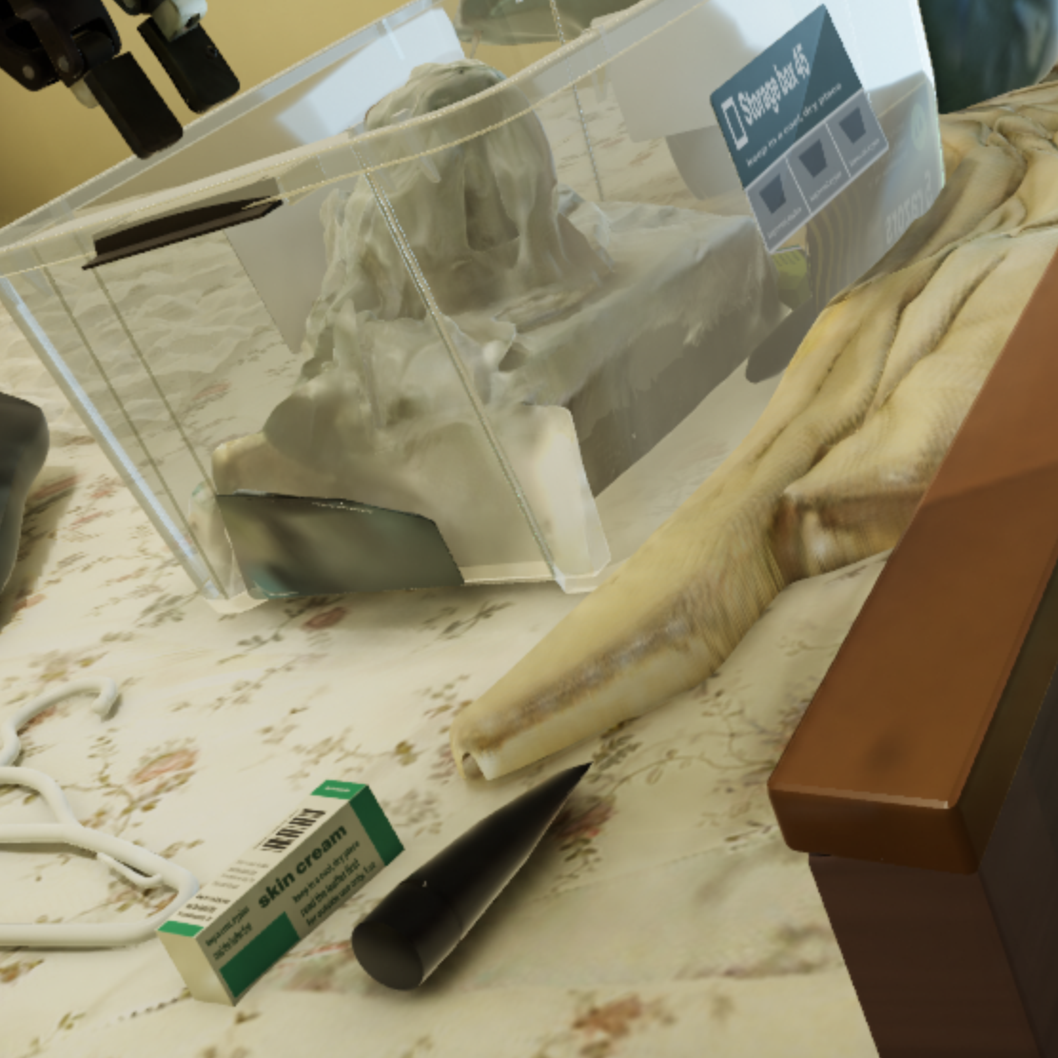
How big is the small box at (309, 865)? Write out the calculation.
True span ≈ 10.7 cm
Opposite edges: (182, 978), (379, 805)
Span in pixels = √((379 − 182)² + (978 − 805)²) = 262 px
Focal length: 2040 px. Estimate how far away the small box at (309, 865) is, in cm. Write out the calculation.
Distance = focal length × true span ÷ span in pixels = 2040 × 10.7 ÷ 262 = 83.3 cm
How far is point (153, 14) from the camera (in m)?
0.709
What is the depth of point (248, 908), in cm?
79.3
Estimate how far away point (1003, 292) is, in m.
1.037
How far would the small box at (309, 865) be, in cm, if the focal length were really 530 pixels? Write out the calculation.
Distance = focal length × true span ÷ span in pixels = 530 × 10.7 ÷ 262 = 21.6 cm
